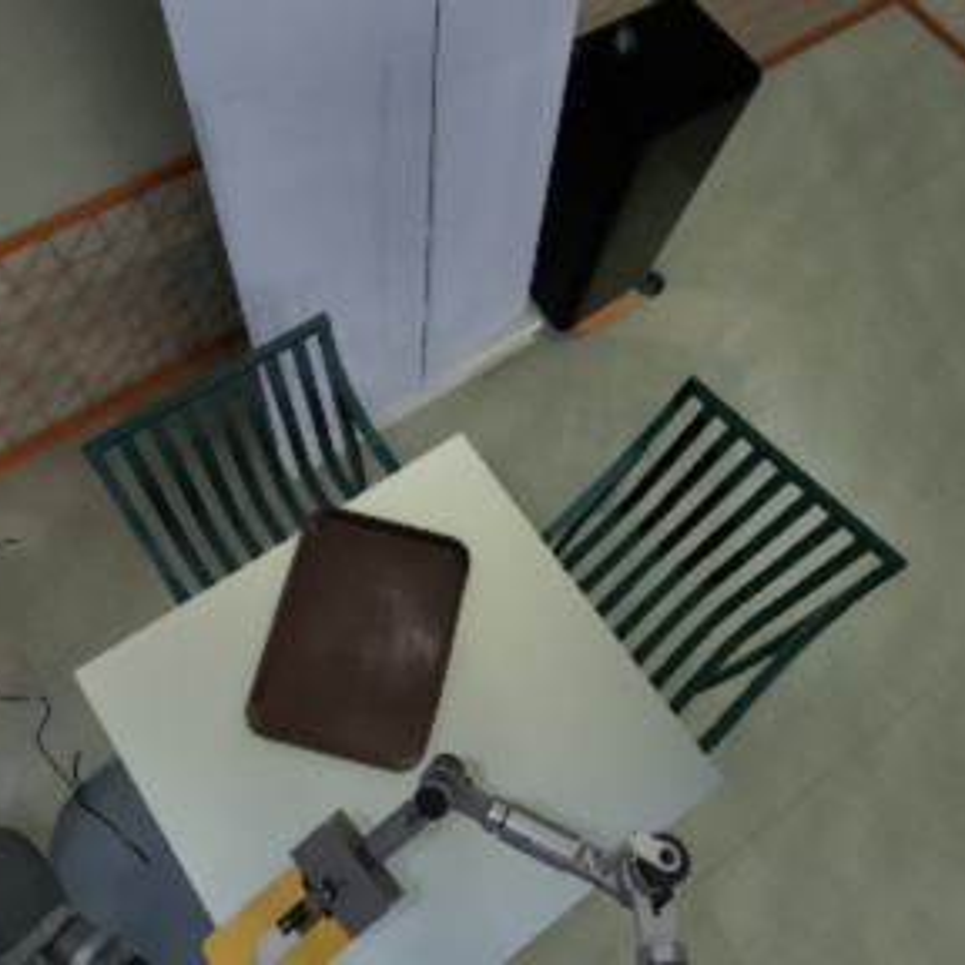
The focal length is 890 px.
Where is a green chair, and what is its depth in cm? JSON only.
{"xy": [758, 450], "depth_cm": 169.1}
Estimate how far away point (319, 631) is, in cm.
152.6
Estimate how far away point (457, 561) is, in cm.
158.9
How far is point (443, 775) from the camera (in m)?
1.173
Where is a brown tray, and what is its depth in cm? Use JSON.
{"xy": [387, 648], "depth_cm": 152.4}
